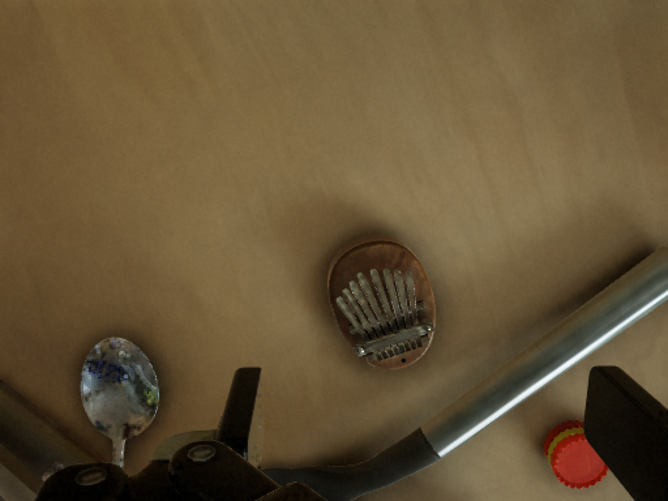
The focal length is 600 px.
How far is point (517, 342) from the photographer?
326 mm

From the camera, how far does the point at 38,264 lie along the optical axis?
30.7 cm

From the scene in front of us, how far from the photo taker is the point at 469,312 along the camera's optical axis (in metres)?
0.32

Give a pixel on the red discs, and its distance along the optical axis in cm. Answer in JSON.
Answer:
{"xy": [578, 423], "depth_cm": 33.3}

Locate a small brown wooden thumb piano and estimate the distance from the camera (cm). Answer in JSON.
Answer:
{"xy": [390, 337], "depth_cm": 30.0}

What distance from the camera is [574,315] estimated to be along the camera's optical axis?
30.6 centimetres

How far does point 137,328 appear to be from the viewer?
31.7 centimetres

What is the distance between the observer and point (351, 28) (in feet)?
0.94

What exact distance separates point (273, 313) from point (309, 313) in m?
0.02

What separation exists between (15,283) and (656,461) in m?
0.30

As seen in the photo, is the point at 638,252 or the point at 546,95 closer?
the point at 546,95

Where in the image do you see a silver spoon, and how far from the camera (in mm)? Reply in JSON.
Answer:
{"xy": [116, 394], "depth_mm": 323}

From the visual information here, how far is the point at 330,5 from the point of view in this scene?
0.928ft

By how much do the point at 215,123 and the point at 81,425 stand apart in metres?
0.18

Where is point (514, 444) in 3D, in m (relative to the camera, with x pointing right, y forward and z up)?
(0.103, 0.341, -0.110)

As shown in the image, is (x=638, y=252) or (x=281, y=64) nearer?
(x=281, y=64)

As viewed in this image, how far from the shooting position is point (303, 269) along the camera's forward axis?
1.025ft

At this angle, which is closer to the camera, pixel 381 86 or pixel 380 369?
pixel 381 86

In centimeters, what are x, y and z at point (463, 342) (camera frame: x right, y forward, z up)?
(7.1, 32.5, -5.0)

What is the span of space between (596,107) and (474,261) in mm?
97

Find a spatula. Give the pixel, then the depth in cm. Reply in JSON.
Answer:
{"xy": [639, 299], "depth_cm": 29.6}
